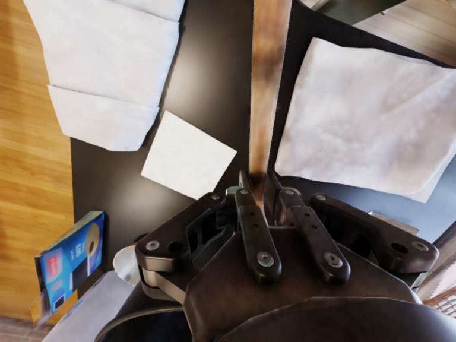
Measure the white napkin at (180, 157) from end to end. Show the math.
True span ≈ 16.8 cm
Opposite edges: (152, 141), (219, 180)
Apparent span = √((219 - 152)² + (180 - 141)²) = 78 px
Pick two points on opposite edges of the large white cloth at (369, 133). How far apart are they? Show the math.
True span ≈ 26.5 cm
Opposite edges: (360, 186), (385, 51)
Apparent span = √((385 - 360)² + (186 - 51)²) = 137 px
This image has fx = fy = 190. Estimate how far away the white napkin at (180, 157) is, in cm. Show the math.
Distance = focal length · true span / apparent span = 190 · 16.8 / 78 = 40.9 cm
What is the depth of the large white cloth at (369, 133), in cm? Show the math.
Distance = focal length · true span / apparent span = 190 · 26.5 / 137 = 36.8 cm
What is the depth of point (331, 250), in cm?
7.6
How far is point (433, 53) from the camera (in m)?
0.986
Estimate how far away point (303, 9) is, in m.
0.318
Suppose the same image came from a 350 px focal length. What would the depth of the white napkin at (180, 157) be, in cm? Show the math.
Distance = focal length · true span / apparent span = 350 · 16.8 / 78 = 75.4 cm
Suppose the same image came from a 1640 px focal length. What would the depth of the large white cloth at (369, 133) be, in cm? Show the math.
Distance = focal length · true span / apparent span = 1640 · 26.5 / 137 = 317.2 cm
